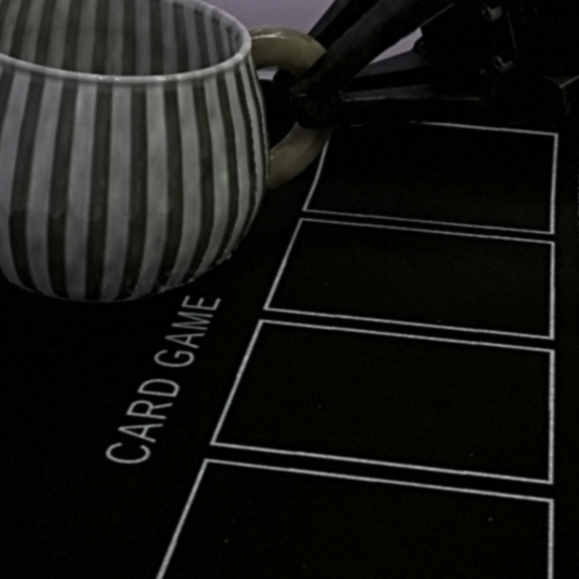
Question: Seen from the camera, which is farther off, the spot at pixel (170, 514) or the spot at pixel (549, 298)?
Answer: the spot at pixel (549, 298)

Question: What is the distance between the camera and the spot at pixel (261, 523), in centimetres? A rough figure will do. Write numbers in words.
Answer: thirty-five centimetres

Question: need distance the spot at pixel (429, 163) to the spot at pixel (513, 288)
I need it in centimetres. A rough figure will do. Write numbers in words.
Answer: ten centimetres

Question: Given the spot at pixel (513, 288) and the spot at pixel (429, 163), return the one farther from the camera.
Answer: the spot at pixel (429, 163)

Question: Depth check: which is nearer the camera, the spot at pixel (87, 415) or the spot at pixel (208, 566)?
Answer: the spot at pixel (208, 566)

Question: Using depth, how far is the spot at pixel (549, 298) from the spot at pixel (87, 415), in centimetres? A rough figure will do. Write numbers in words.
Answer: sixteen centimetres

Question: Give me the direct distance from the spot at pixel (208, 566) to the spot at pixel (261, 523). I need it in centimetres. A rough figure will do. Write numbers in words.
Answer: two centimetres

